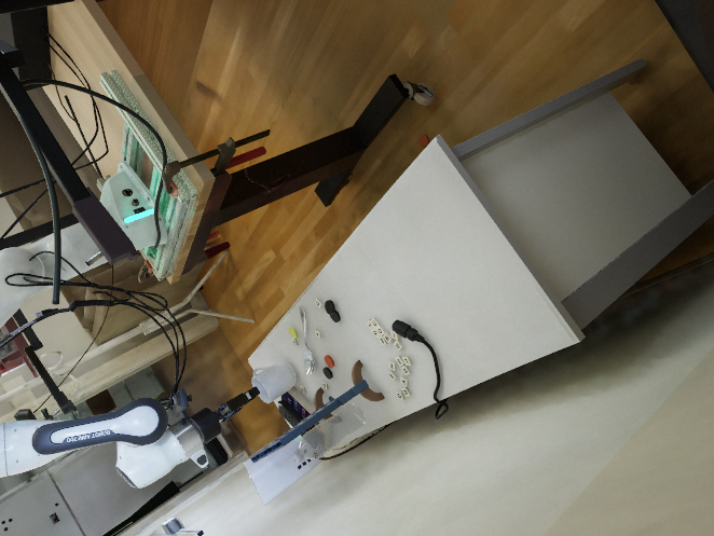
3D dist the surface at <515, 7> to the surface at <551, 109> (meters) = 0.48
farther from camera (the white mug located at <269, 387> vs the black power cord located at <414, 335>) = white mug
less depth (the surface at <551, 109> vs the surface at <492, 16>) = surface at <551, 109>
the surface at <492, 16> to the black power cord located at <414, 335> dist (meters) = 0.83
z offset the surface at <549, 24> from the surface at <548, 169> (meters) = 0.33
